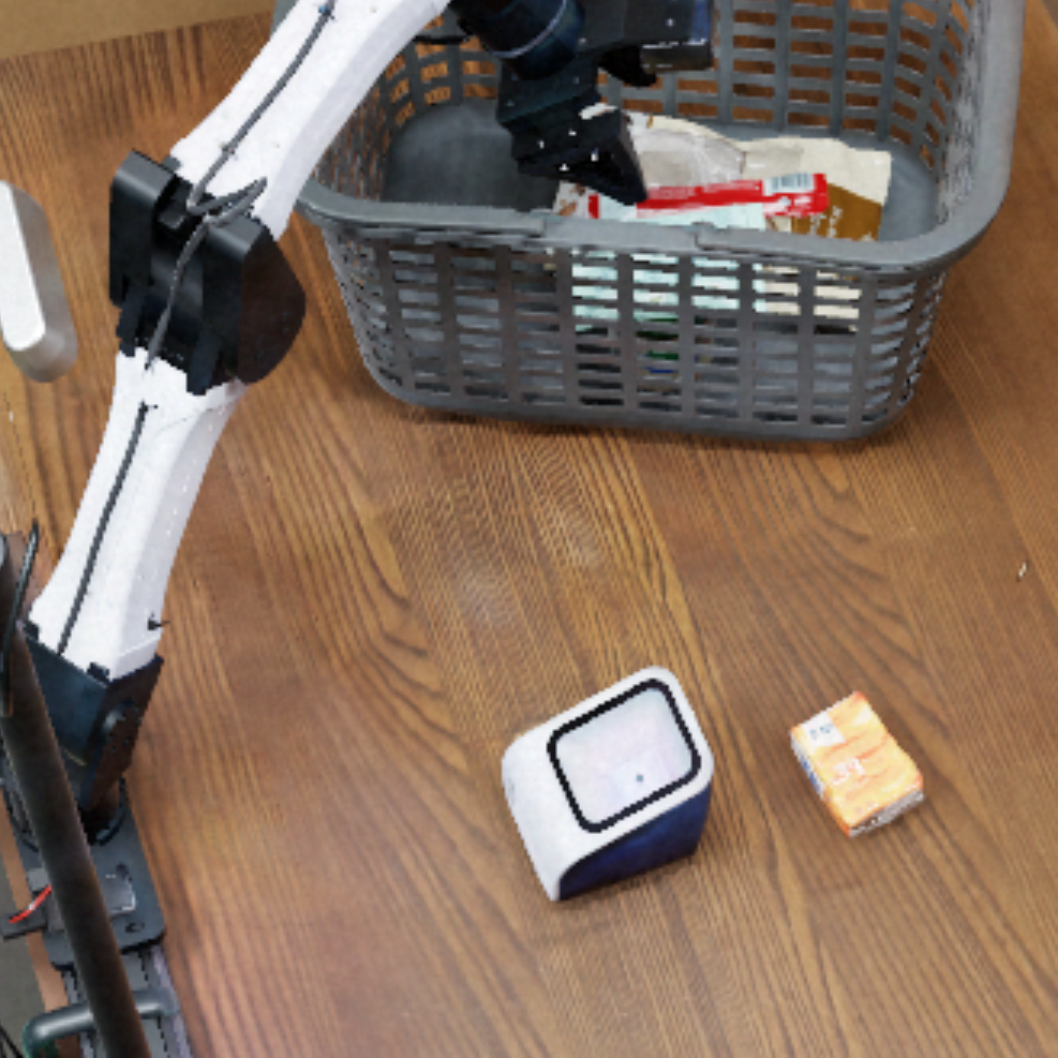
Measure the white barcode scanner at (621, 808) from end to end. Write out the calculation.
Real size ≈ 10.6 cm
Edges: (576, 704), (649, 870)
Size in pixels = sqrt((649 - 576)^2 + (870 - 704)^2) = 181 px
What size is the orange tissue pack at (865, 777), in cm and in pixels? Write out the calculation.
Real size ≈ 7.7 cm
Edges: (825, 711), (890, 819)
Size in pixels = sqrt((890 - 825)^2 + (819 - 711)^2) = 126 px
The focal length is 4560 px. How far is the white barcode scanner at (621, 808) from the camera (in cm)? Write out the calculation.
Depth = focal length * real size / size in pixels = 4560 * 10.6 / 181 = 267.0 cm
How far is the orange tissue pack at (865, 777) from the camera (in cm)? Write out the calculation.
Depth = focal length * real size / size in pixels = 4560 * 7.7 / 126 = 278.7 cm
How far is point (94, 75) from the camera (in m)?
3.03
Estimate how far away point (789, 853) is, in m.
2.70
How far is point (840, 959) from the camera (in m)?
2.66
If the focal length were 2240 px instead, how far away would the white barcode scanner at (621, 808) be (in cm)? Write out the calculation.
Depth = focal length * real size / size in pixels = 2240 * 10.6 / 181 = 131.2 cm
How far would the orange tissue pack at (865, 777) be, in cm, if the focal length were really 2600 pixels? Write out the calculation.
Depth = focal length * real size / size in pixels = 2600 * 7.7 / 126 = 158.9 cm
